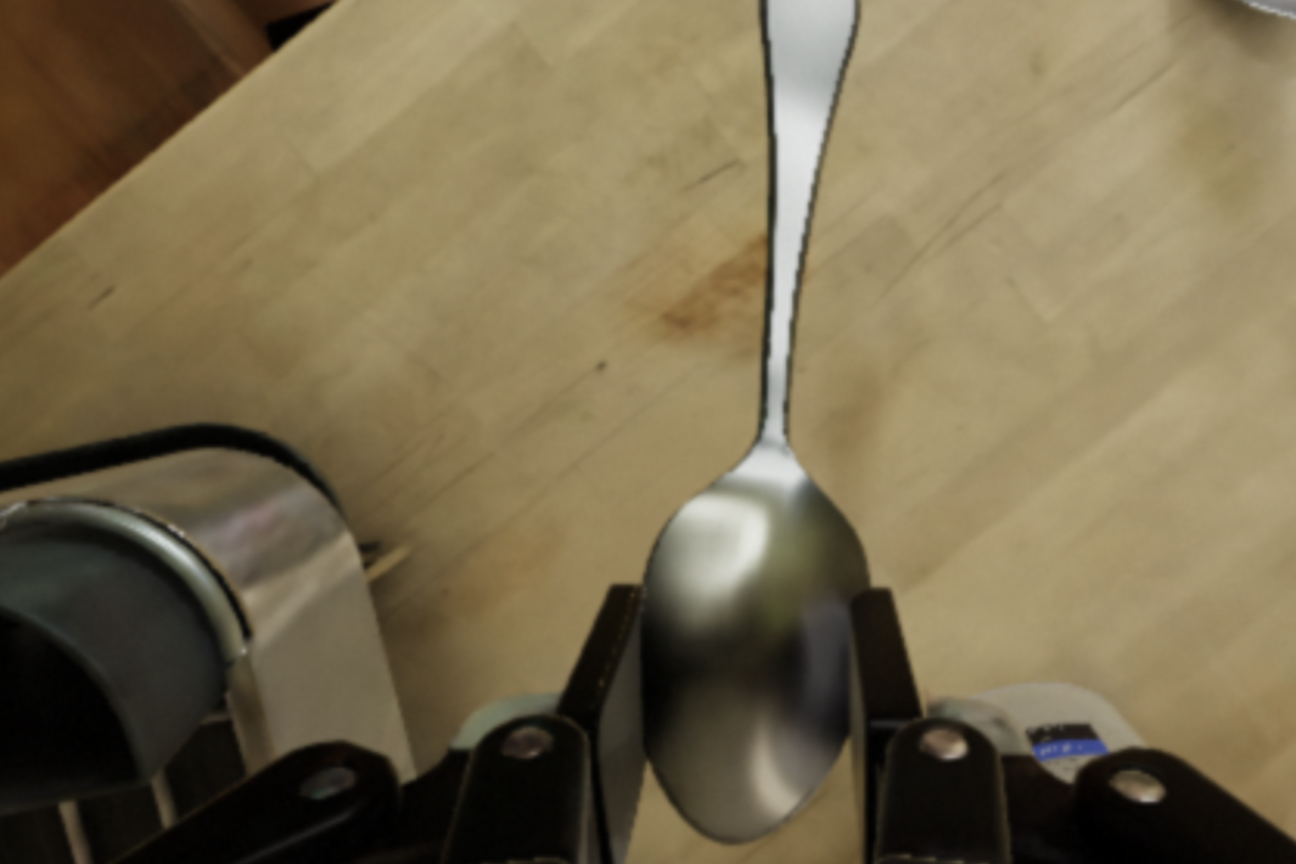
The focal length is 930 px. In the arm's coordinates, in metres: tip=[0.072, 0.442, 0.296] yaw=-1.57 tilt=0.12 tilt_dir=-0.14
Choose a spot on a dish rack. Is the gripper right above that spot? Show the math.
Dish rack: at (287, 548)
Spot straight below the gripper: (763, 422)
Error right in the image ≈ -0.131 m
Error up in the image ≈ -0.019 m
Image right, in the arm's axes = (cos(yaw), sin(yaw)) = (cos(-1.57), sin(-1.57)) = (0.001, -1.000)
Image up, in the arm's axes = (-sin(yaw), cos(yaw)) = (1.000, 0.001)
Move = error right × image right + error up × image up = -0.131 × (0.001, -1.000) + (-0.019) × (1.000, 0.001) = (-0.019, 0.131) m
Target = tip + move = (0.072, 0.442) + (-0.019, 0.131) = (0.053, 0.573) m
Length of the move = √((-0.019)² + 0.131²) = 0.132 m
Lined up (within 0.02 m)? 0.132 ≥ 0.02, so no
